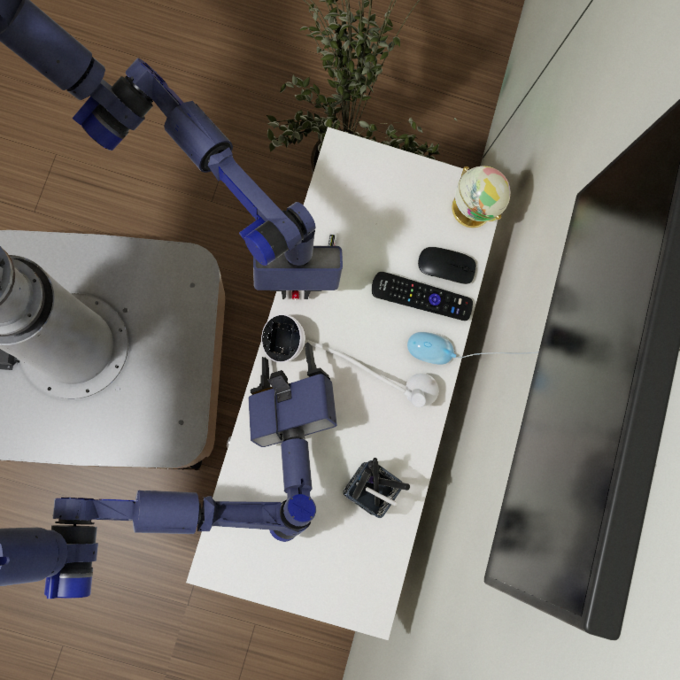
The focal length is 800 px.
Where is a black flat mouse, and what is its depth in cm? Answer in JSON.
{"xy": [457, 270], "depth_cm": 153.1}
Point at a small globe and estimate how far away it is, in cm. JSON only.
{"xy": [469, 206], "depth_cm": 146.6}
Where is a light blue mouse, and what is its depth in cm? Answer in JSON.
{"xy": [427, 349], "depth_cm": 148.9}
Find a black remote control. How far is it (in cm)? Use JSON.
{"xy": [392, 289], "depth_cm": 151.1}
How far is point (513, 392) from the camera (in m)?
1.292
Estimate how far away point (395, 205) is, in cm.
156.7
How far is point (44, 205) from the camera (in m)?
2.267
